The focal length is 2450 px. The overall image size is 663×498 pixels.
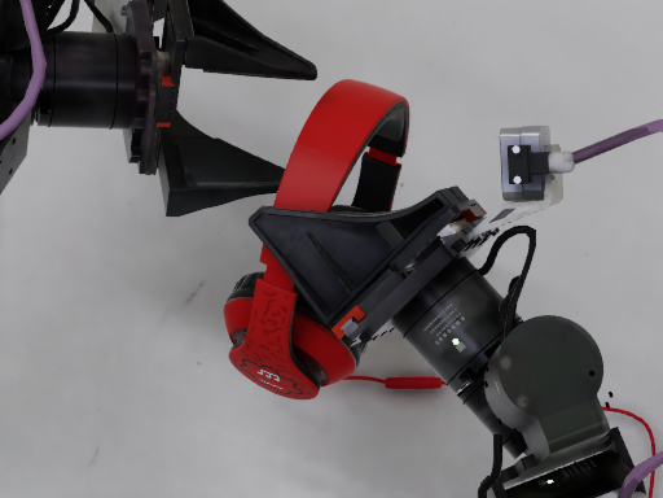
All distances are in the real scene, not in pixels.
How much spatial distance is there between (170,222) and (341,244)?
325mm

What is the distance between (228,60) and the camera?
1.399 metres

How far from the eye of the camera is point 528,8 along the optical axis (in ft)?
5.776

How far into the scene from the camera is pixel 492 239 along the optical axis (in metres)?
1.693

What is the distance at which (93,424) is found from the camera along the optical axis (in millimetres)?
1643

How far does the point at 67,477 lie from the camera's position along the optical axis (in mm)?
1629

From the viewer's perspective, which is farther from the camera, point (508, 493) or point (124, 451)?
point (124, 451)

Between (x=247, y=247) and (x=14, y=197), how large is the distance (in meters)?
0.167

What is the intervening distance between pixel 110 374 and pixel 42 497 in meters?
0.096

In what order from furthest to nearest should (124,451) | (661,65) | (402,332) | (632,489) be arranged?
1. (661,65)
2. (124,451)
3. (402,332)
4. (632,489)

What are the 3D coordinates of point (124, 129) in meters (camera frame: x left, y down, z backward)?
(0.123, -0.071, -1.454)

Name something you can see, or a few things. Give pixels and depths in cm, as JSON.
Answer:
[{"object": "red headphone cable", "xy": [391, 384], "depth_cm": 164.7}]

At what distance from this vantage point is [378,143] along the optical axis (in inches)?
60.66

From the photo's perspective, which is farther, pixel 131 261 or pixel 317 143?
pixel 131 261

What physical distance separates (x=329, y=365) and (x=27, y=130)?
0.231 metres

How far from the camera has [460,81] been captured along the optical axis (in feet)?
5.705

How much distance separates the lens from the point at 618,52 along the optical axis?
174.7 centimetres

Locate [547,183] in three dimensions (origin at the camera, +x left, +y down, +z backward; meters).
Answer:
(-0.120, -0.036, -1.362)
